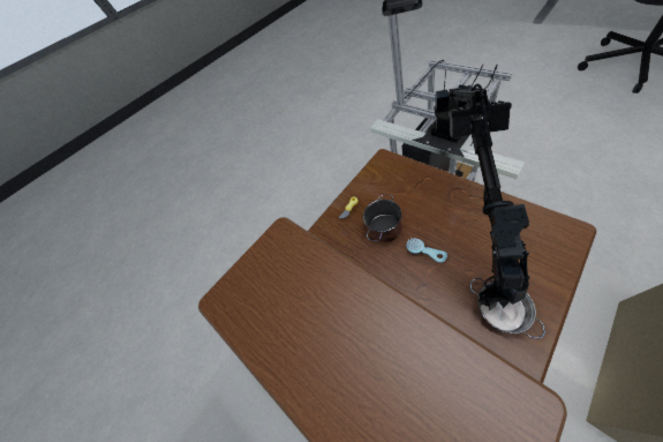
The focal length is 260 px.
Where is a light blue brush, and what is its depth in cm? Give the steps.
Location: (412, 247)
Opposite edges: (407, 243), (447, 256)
Size in the image = sqrt((447 - 407)^2 + (256 - 243)^2) = 42 px
Physical size: about 9.9 cm
Depth = focal length * physical size / size in the image = 260 * 9.9 / 42 = 61.3 cm
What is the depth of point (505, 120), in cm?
48.4
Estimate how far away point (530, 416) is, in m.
0.349
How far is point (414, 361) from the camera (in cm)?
40.9
